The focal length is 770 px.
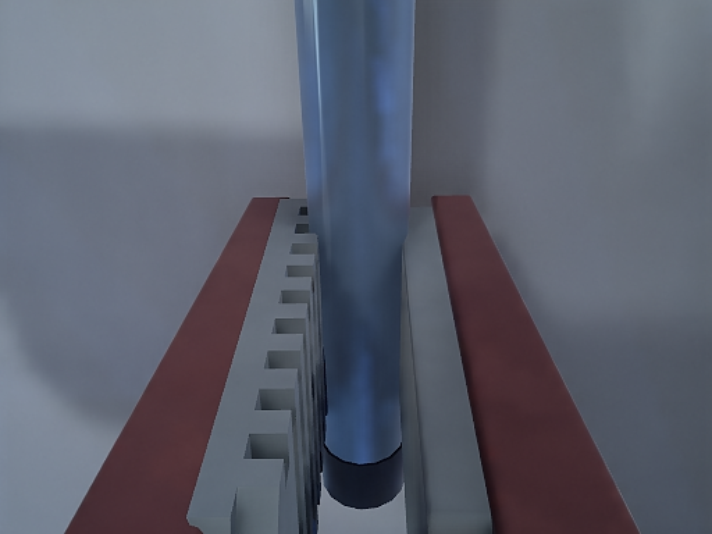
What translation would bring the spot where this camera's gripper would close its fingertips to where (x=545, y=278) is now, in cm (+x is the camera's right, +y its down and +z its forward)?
(2.2, -0.1, 1.7)

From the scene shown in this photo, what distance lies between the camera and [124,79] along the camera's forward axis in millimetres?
92

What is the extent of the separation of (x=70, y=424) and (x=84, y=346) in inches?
0.98

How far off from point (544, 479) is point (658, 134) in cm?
5.2

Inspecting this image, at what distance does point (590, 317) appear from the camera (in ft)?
0.311

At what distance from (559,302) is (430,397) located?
54 millimetres

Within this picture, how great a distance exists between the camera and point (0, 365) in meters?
0.138

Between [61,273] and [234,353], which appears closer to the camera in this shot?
[234,353]

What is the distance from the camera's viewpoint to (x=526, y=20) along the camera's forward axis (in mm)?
74

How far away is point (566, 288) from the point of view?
0.093m

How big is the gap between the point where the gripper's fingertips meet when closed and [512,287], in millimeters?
23

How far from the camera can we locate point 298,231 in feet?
0.215

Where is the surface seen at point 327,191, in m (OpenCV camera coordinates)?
(-0.002, -0.006, 0.059)

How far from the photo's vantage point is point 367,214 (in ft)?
0.197

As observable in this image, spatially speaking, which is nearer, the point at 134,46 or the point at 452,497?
the point at 452,497

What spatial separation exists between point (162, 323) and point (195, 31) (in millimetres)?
49

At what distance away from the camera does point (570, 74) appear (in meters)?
0.076

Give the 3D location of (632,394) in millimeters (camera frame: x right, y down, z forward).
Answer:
(36, 17, 101)

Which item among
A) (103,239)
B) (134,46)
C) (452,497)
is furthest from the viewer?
(103,239)

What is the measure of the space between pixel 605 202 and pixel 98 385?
92 millimetres

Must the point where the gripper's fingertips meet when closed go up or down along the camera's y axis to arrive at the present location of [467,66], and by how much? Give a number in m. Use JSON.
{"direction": "up", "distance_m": 0.023}

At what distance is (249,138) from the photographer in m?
0.092

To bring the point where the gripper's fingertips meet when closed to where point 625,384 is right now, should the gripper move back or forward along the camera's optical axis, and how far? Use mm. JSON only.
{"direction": "forward", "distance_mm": 24}

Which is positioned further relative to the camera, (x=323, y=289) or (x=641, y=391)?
(x=641, y=391)

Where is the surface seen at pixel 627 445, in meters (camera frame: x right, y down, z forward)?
(0.038, 0.025, 0.107)

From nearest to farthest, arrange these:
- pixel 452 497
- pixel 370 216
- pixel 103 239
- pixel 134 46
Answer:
1. pixel 452 497
2. pixel 370 216
3. pixel 134 46
4. pixel 103 239
